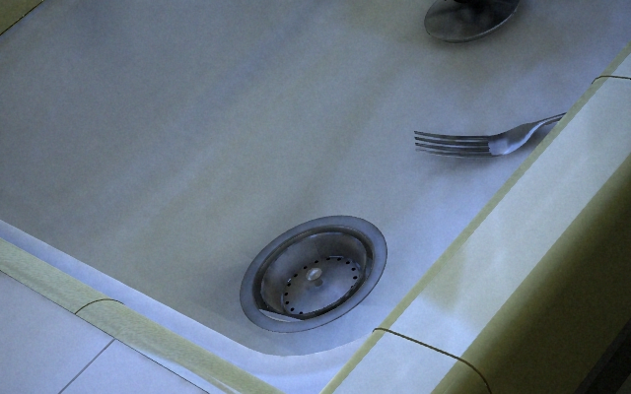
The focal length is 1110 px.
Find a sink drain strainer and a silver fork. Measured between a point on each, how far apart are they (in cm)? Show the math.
Sink drain strainer: at (271, 250), depth ≈ 77.2 cm
Silver fork: at (518, 137), depth ≈ 74.9 cm
Difference across the image ≈ 18.4 cm
Depth difference = 77.2 - 74.9 = 2.3 cm
Straight-line distance = sqrt(difference across the image^2 + depth difference^2) = sqrt(18.4^2 + 2.3^2) = 18.5 cm
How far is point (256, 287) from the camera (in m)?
0.75
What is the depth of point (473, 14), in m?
0.86
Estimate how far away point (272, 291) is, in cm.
75.6
